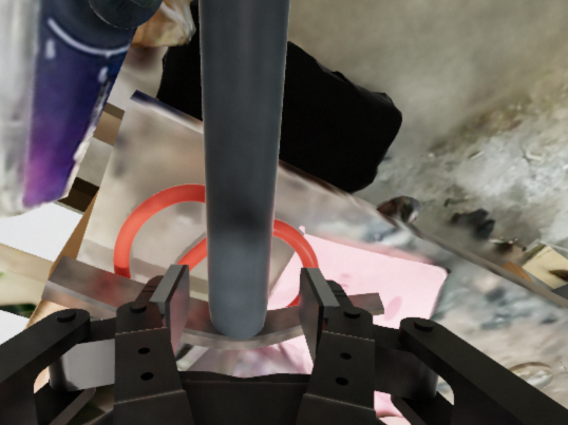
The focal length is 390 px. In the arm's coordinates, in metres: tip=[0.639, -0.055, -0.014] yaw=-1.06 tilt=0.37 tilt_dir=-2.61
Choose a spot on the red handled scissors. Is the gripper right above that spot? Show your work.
Red handled scissors: at (163, 198)
Where the gripper would land: (244, 257)
Gap right in the image ~ -0.039 m
Gap up in the image ~ 0.013 m
Image right, in the arm's axes = (cos(yaw), sin(yaw)) = (cos(-1.06), sin(-1.06)) = (0.489, -0.872)
Image up, in the arm's axes = (-sin(yaw), cos(yaw)) = (0.872, 0.489)
Move = gap right * image right + gap up * image up = -0.039 * (0.489, -0.872) + 0.013 * (0.872, 0.489) = (-0.008, 0.040) m
Goal = tip + move = (0.639, -0.055) + (-0.008, 0.040) = (0.631, -0.015) m
Distance to move = sqrt((-0.008)**2 + 0.040**2) = 0.041 m
Lined up (within 0.02 m)? 0.041 >= 0.02, so no
